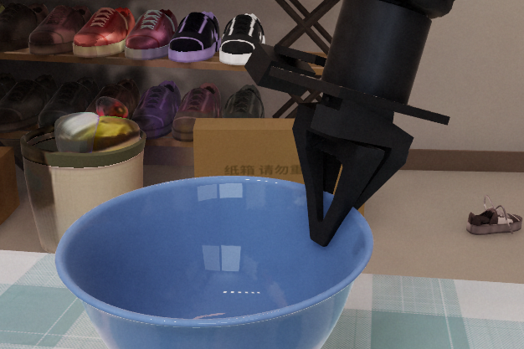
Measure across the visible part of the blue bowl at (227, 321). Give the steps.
Physical span ~ 13.6 cm
Edges: (63, 283), (353, 283)
Span in the image = 353 - 63 = 290 px
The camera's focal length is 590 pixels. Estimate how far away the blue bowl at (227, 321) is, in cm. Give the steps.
Distance = focal length * physical span / span in the image = 590 * 13.6 / 290 = 27.7 cm
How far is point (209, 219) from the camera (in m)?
0.403
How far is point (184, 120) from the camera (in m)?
1.549
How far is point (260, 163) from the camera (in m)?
1.419
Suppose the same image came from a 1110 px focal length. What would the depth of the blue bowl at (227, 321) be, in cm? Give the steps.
Distance = focal length * physical span / span in the image = 1110 * 13.6 / 290 = 52.1 cm
